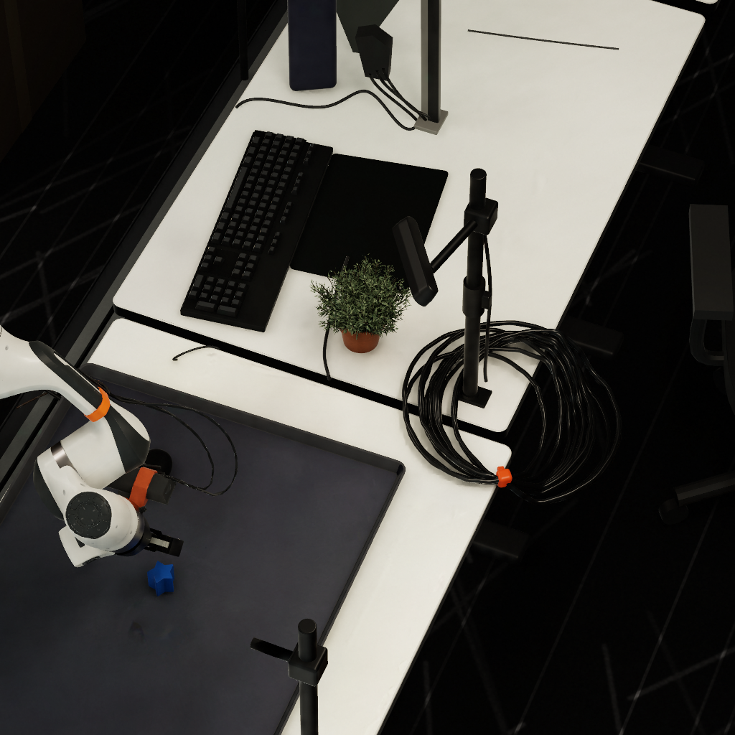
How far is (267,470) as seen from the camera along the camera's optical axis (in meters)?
4.358

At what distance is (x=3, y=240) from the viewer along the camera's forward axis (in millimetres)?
5703

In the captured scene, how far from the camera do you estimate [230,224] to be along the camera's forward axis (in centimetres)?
467.0

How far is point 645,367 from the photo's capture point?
5.488m

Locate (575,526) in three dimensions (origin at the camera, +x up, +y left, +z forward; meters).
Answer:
(-0.321, -0.419, 5.225)

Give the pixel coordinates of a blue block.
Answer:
[161,585]

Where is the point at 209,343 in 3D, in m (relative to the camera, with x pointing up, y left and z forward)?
(0.042, 0.277, 4.547)

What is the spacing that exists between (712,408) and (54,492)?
1.945 metres

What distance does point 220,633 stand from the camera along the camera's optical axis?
4.152m

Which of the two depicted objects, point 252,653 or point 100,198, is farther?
point 100,198

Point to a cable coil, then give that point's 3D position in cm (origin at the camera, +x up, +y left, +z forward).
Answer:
(555, 344), at (4.0, -32.5, 447.0)

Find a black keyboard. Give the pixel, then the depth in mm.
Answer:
(242, 279), 4596 mm

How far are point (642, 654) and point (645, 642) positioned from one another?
0.101 feet

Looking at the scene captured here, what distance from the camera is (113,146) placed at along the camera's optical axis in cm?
588.6

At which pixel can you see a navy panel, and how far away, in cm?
(317, 74), 487.8 cm

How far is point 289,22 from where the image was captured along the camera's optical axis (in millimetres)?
4774

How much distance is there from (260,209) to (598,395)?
1060mm

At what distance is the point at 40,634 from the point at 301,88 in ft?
4.205

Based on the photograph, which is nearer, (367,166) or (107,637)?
(107,637)

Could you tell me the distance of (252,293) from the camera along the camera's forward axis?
15.014ft

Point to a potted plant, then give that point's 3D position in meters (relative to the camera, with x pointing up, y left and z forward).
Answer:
(355, 319), at (0.081, 0.020, 4.407)
